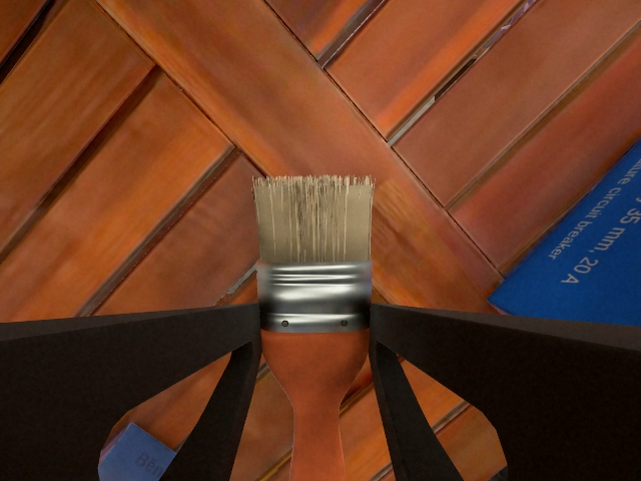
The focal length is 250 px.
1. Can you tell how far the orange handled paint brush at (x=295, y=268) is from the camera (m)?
about 0.074 metres
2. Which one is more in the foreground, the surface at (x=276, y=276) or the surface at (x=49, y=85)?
the surface at (x=276, y=276)
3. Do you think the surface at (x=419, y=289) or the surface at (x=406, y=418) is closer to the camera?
the surface at (x=406, y=418)
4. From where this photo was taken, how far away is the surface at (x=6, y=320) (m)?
about 0.123 metres
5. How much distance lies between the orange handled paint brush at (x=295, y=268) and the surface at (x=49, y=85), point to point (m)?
about 0.133 metres
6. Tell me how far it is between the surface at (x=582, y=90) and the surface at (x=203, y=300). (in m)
about 0.198 metres
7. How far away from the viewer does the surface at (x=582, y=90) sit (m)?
about 0.113 metres
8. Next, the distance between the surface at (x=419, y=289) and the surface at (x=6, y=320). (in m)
about 0.201 metres
